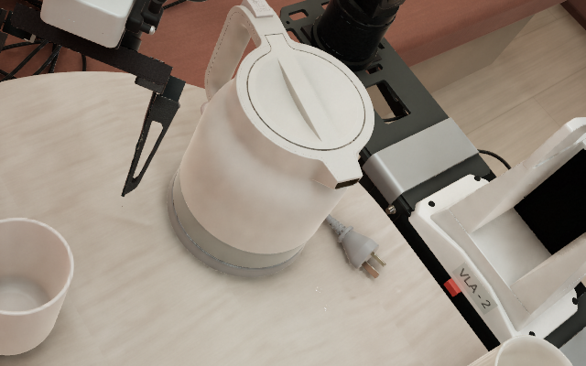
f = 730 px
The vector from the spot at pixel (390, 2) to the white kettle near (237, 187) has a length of 0.363 m.
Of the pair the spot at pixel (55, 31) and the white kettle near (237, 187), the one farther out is the white kettle near (237, 187).
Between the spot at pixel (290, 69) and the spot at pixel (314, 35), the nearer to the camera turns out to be the spot at pixel (290, 69).
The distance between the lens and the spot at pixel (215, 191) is 0.596 m.
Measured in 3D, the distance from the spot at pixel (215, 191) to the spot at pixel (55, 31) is 0.199 m.
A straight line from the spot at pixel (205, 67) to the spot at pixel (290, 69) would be 0.671 m long.
